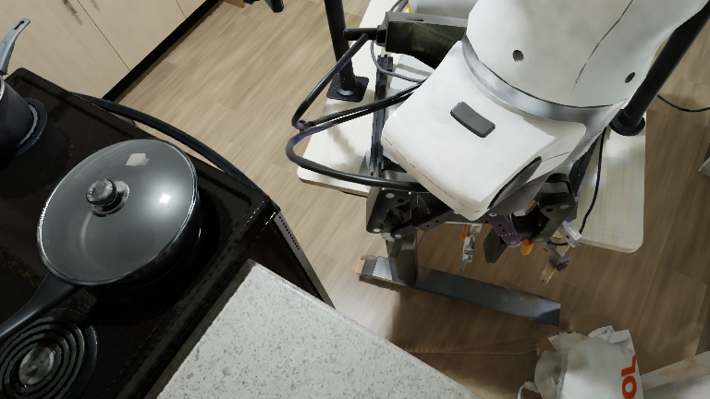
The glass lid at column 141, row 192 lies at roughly 27.8 in from the camera.
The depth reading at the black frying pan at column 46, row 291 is 26.4 in.
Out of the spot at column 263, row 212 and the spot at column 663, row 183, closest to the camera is the spot at column 263, row 212.
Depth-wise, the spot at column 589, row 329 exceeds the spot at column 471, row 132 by 50.2 in.
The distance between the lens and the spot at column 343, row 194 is 73.0 in.
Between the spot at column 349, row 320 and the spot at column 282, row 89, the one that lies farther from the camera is the spot at column 282, row 89.
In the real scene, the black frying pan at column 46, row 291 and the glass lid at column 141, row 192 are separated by 7.8 in, point to point.
